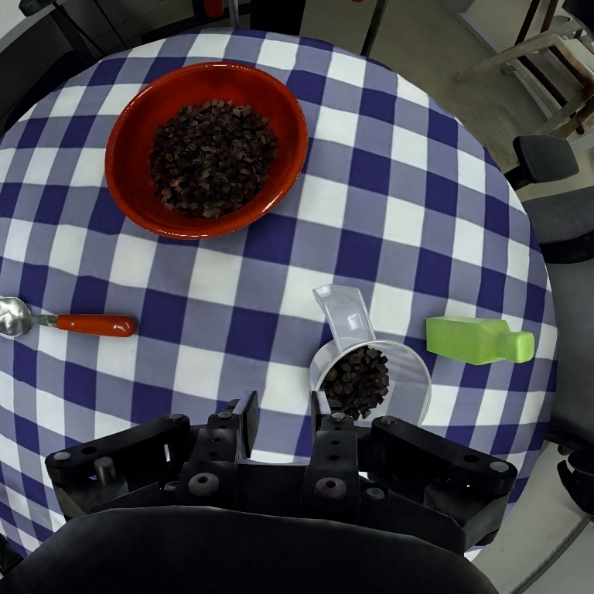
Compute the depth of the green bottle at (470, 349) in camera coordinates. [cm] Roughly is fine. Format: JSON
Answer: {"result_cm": 21}
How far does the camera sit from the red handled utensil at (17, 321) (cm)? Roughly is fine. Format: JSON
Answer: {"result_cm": 23}
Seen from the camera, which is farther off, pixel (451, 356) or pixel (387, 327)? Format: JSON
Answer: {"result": "pixel (387, 327)"}
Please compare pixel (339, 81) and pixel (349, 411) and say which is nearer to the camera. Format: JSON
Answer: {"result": "pixel (349, 411)"}
